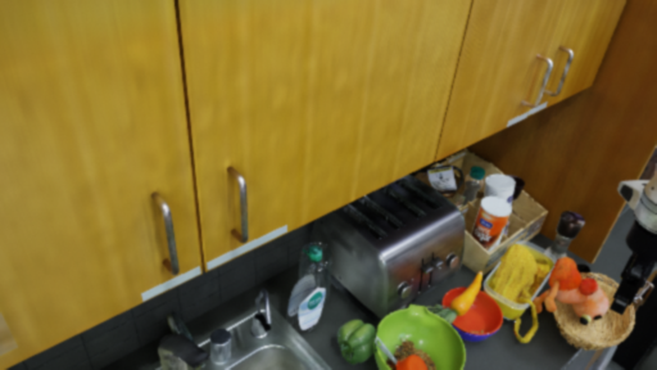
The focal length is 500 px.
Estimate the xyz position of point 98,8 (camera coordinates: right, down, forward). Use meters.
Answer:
(-0.184, -0.141, 0.401)

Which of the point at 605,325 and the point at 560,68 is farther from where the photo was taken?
the point at 605,325

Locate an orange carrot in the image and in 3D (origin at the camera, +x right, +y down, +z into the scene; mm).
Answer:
(460, 302), at (302, 270, 1151)

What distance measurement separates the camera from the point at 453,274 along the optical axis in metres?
1.283

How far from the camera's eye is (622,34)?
1.143m

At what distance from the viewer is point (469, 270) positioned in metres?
1.345

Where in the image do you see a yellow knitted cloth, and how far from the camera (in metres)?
(519,278), 1.235 metres

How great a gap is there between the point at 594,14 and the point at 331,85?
72.2cm

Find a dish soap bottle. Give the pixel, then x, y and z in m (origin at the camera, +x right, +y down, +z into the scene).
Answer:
(306,293), at (-0.047, 0.229, 1.057)

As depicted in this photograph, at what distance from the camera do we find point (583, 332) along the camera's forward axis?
47.05 inches

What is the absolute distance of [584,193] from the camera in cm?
134.5

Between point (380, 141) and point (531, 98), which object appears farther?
point (531, 98)

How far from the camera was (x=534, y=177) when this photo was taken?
1446 mm

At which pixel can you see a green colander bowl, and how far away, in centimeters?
(439, 343), 110.6 centimeters

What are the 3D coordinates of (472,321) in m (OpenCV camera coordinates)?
(0.343, 0.325, 1.191)

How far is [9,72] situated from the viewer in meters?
0.382

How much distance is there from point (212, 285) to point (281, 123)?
0.651 m

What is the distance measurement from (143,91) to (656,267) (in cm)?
151.1

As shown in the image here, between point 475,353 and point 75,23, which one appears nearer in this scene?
point 75,23

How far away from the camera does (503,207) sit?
127.3 cm

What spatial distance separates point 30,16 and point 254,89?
0.739ft
